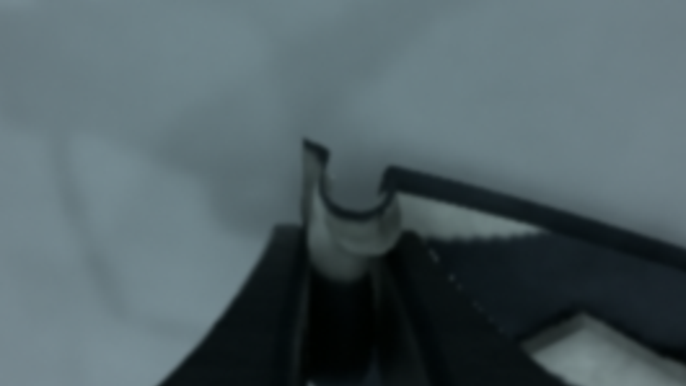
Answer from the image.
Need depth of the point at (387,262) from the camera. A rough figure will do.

10 cm.

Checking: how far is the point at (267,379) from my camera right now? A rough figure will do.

7 cm.

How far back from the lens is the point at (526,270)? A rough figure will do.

11 cm.

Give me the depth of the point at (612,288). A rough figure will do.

11 cm.

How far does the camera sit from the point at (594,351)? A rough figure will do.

11 cm.

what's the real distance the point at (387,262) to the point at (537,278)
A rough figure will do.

3 cm.

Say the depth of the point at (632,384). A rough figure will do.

12 cm.

